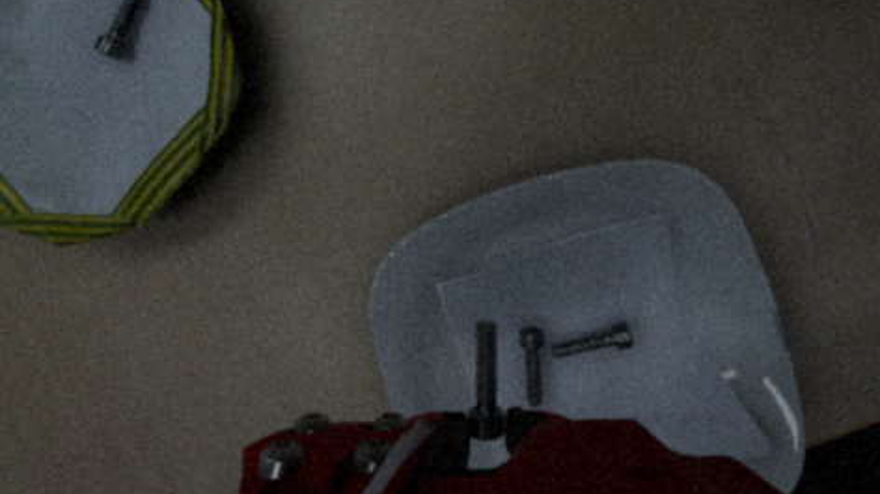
(1) What's the sideways correction so the jaws line up with the white plate at pixel x=731, y=265?
Solution: 3.9in right.
(2) Need the vertical delta between the gripper's pointing axis and the white plate at pixel x=731, y=265 in gripper coordinates.
Solution: 1.8in up.
(3) Teleop check — nudging the hand 0.7in forward, would it still be short of the white plate at pixel x=731, y=265? Yes or no?
Solution: Yes.
